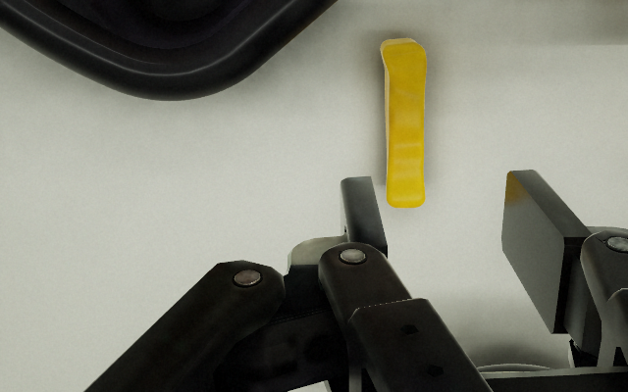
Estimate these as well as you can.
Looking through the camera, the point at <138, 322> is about 248mm away.
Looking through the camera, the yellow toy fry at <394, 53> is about 202mm away.
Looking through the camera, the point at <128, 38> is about 183mm away.
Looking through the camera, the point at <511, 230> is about 164mm away.
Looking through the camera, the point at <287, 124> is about 221mm away.
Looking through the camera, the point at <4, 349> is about 251mm away.
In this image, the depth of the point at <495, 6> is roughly 208mm.
